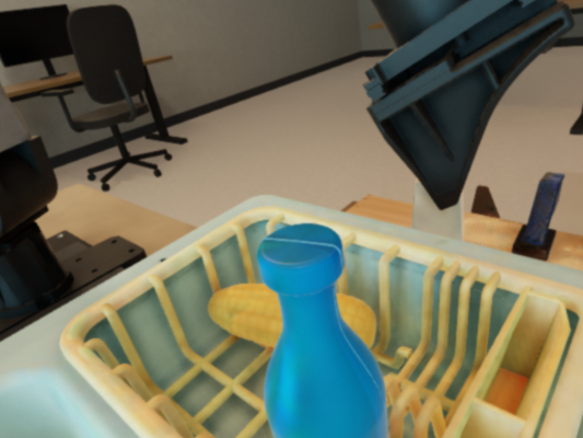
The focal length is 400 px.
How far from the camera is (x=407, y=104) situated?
21.2cm

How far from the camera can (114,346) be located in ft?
0.64

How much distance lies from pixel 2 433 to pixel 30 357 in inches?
1.20

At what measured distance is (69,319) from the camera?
0.19 m

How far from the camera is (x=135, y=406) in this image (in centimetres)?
13.0

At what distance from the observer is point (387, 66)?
21.0 cm

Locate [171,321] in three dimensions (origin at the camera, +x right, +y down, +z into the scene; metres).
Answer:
(-0.062, 0.053, 0.207)

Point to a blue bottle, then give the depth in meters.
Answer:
(317, 357), 0.085 meters

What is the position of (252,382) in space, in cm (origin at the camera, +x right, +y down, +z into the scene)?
(-2.0, 8.5, 20.5)

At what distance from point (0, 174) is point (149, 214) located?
0.25 metres

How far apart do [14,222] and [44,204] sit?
0.04 m

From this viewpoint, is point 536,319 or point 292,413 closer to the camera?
point 292,413

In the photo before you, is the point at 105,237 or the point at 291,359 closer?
the point at 291,359

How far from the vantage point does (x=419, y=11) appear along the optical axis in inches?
7.86

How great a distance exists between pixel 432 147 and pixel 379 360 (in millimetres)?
128

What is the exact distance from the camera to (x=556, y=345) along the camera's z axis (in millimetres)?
121

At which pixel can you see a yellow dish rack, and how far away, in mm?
[527,344], 150 mm

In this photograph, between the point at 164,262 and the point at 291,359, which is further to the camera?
the point at 164,262

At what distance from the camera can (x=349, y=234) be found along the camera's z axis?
200mm
